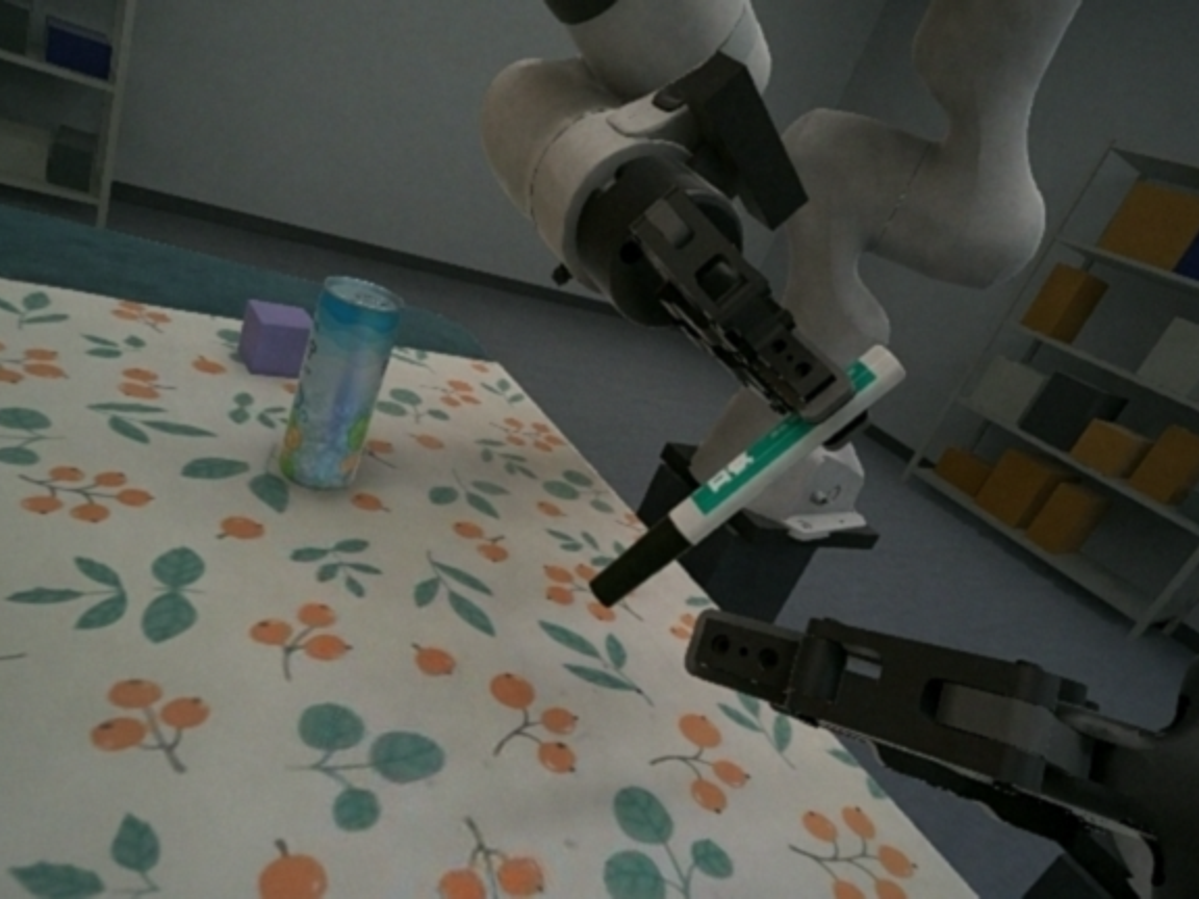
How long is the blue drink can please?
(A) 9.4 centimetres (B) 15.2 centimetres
B

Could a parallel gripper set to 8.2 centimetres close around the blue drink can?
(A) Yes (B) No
A

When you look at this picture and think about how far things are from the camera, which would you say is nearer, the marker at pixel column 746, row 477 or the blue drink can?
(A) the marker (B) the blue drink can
A

